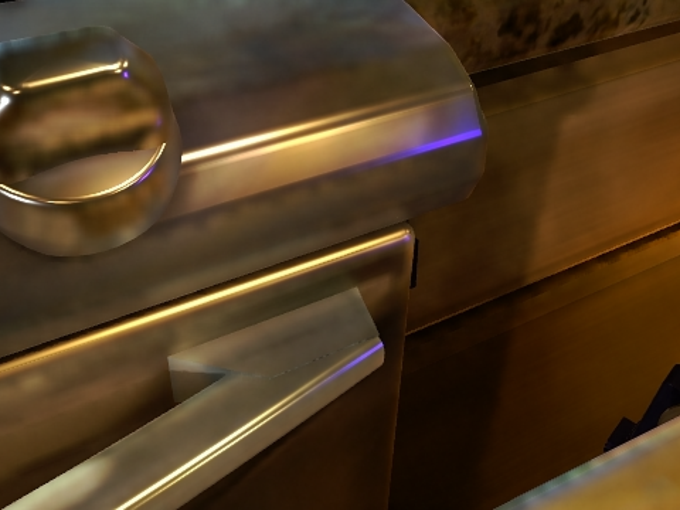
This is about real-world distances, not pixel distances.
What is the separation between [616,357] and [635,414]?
0.107 metres

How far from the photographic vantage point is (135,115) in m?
0.176

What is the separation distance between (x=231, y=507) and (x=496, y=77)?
0.667 feet

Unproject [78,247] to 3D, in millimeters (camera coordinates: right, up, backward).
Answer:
(-57, 2, -181)

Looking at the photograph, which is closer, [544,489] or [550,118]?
[544,489]

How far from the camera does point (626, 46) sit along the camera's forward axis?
0.376 metres

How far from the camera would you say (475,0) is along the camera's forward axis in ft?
0.941

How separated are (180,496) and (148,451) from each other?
0.044 ft

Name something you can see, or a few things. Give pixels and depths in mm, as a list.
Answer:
- stove knob (31, 167): 171 mm

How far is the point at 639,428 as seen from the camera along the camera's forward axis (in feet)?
1.011

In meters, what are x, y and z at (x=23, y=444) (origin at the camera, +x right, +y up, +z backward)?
(-0.081, -0.048, -0.214)

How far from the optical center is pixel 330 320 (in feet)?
0.766

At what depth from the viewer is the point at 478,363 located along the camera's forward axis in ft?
1.524

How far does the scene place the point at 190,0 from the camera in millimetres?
237

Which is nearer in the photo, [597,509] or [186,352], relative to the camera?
[597,509]

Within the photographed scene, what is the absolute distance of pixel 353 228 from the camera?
0.231 m

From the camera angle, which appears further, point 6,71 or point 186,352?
point 186,352

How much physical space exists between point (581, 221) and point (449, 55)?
0.224 metres
